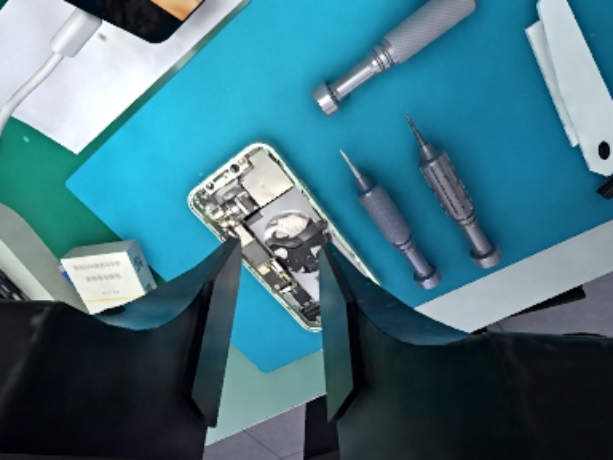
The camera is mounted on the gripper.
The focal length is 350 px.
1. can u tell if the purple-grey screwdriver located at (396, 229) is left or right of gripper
Right.
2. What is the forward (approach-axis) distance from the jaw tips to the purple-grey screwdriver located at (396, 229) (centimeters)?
5.1 centimetres.
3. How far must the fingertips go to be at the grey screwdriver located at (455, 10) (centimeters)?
13.2 centimetres.
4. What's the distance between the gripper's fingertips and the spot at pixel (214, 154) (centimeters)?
10.5 centimetres.
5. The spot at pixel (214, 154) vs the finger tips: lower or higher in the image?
Higher.
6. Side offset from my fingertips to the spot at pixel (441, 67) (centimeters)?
Right: 8.2 centimetres.
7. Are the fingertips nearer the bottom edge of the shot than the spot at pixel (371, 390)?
No.
